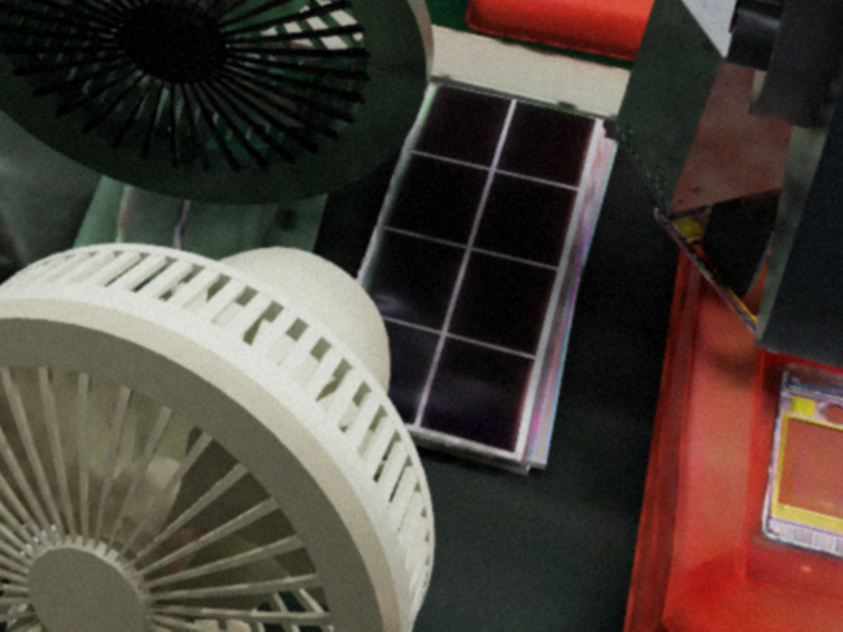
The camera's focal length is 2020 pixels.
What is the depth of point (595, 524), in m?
0.844
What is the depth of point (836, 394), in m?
0.845
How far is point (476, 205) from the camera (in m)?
0.969
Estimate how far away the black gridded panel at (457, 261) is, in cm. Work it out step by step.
Actual span ≈ 8.9 cm
Edges: (372, 241), (560, 286)
Apparent span = √((560 − 372)² + (286 − 241)²) = 193 px
Depth = focal length × actual span ÷ apparent span = 2020 × 8.9 ÷ 193 = 93.2 cm
